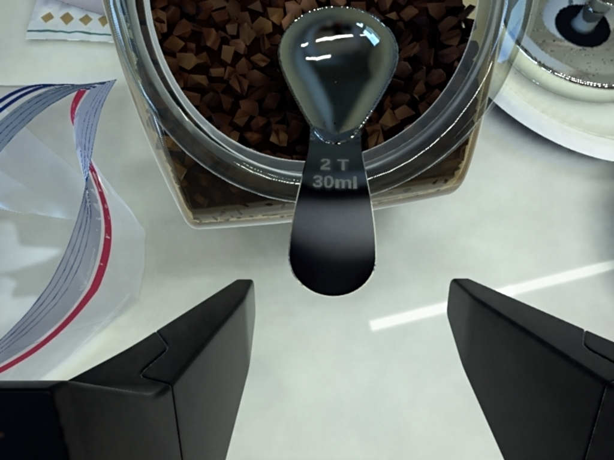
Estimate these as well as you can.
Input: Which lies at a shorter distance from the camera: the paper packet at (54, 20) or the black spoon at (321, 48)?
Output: The black spoon is nearer.
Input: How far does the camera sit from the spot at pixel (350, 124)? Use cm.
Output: Roughly 17.4cm from the viewpoint.
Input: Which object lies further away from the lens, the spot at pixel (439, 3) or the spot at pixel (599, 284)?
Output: It's the spot at pixel (599, 284).
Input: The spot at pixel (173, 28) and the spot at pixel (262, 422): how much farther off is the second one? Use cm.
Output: It's 4.3cm farther away.
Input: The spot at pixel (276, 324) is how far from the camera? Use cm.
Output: Approximately 24.9cm.
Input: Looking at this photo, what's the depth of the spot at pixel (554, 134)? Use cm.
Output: It's about 26.7cm away.
